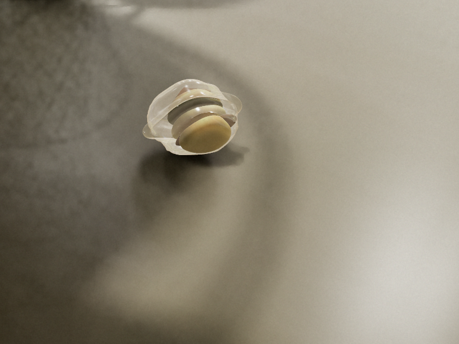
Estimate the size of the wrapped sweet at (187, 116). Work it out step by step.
True span ≈ 4.2 cm
Opposite edges: (154, 98), (231, 139)
Span in pixels = sqrt((231 - 154)^2 + (139 - 98)^2) = 87 px
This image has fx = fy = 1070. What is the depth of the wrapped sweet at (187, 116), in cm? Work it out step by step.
Depth = focal length * true span / span in pixels = 1070 * 4.2 / 87 = 51.7 cm
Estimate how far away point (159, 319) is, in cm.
40.8
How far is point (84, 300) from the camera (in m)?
0.410
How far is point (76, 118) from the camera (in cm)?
53.3
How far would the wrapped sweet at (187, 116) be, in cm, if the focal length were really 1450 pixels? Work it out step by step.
Depth = focal length * true span / span in pixels = 1450 * 4.2 / 87 = 70.0 cm
